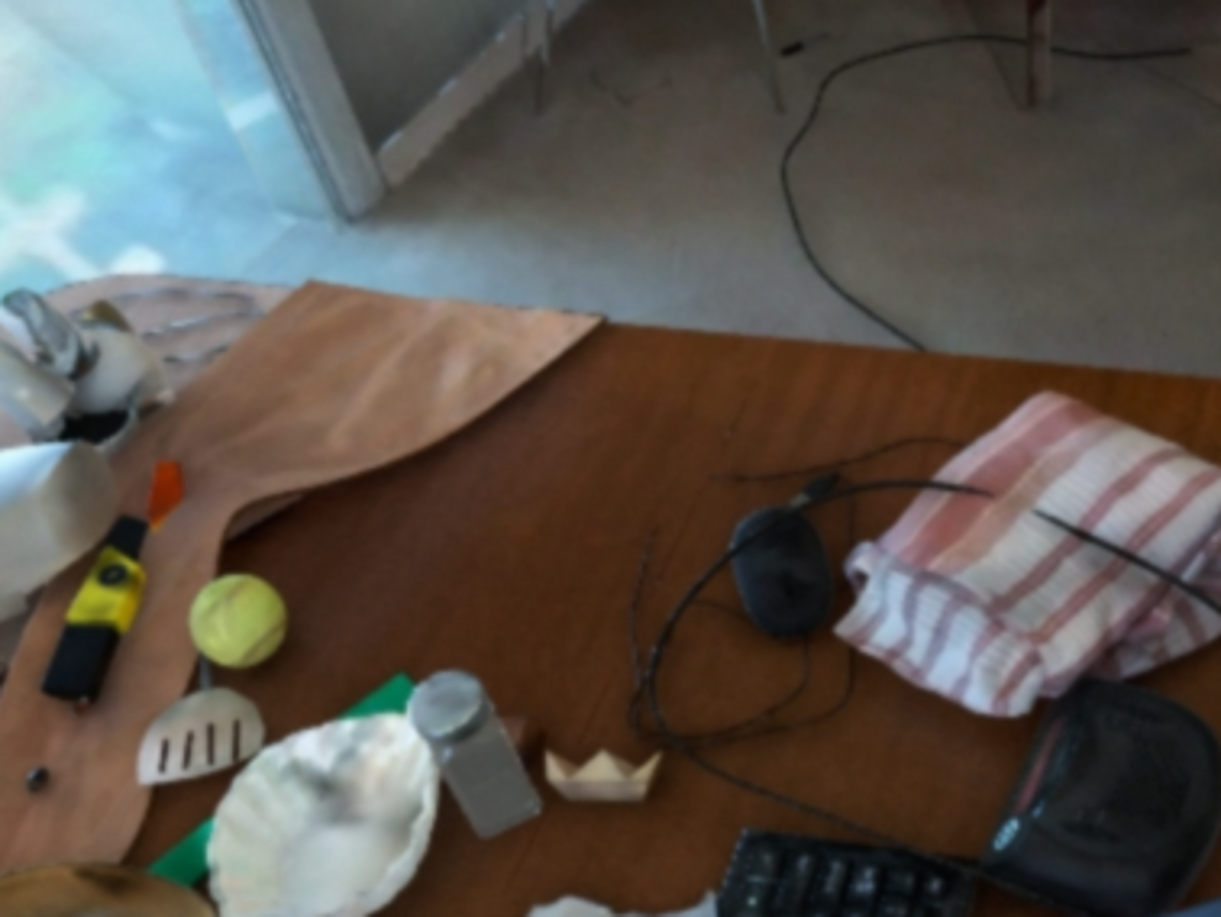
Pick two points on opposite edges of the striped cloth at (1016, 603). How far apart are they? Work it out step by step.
Physical size ≈ 21.4 cm
Opposite edges: (911, 684), (1201, 462)
Size in the image = √((1201 − 911)² + (684 − 462)²) = 365 px
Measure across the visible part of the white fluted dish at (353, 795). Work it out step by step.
Physical size ≈ 14.3 cm
Opposite edges: (206, 863), (438, 793)
Size in the image = √((438 − 206)² + (863 − 793)²) = 242 px
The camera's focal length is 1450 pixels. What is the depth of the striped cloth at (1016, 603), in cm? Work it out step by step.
Depth = focal length × physical size / size in the image = 1450 × 21.4 / 365 = 85.0 cm
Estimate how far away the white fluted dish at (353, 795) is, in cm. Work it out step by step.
Depth = focal length × physical size / size in the image = 1450 × 14.3 / 242 = 85.7 cm
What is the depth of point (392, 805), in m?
0.89
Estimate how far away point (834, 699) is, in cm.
88.5
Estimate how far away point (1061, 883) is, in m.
0.74
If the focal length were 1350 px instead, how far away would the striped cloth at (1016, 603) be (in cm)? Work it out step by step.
Depth = focal length × physical size / size in the image = 1350 × 21.4 / 365 = 79.2 cm
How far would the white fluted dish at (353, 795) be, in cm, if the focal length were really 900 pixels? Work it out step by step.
Depth = focal length × physical size / size in the image = 900 × 14.3 / 242 = 53.2 cm
